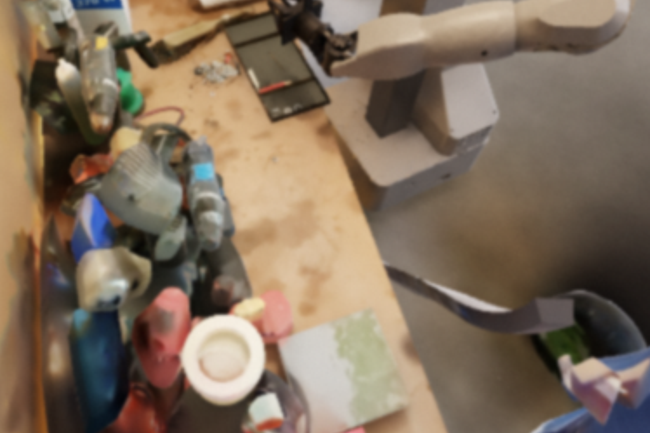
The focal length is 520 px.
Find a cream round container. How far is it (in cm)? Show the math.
Position in the image: (232, 360)
Edges: (198, 357), (249, 357)
Span in the image = 249 − 198 = 51 px
True span ≈ 7.6 cm
Distance = focal length × true span ÷ span in the image = 520 × 7.6 ÷ 51 = 77.5 cm
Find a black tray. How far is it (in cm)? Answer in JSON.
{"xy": [249, 37], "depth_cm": 135.2}
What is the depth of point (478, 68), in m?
1.808
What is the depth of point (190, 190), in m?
0.909
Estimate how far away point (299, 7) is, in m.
1.084
